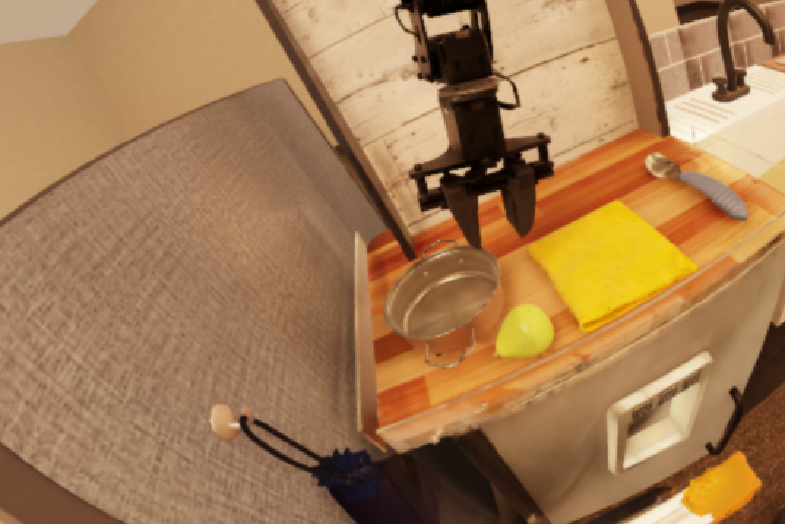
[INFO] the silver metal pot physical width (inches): 3.8
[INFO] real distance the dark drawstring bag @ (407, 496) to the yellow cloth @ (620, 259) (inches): 8.8
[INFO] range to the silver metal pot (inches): 12.5
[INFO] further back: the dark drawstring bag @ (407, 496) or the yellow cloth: yellow cloth
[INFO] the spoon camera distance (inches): 12.3
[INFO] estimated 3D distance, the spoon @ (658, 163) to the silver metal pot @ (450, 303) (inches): 10.2
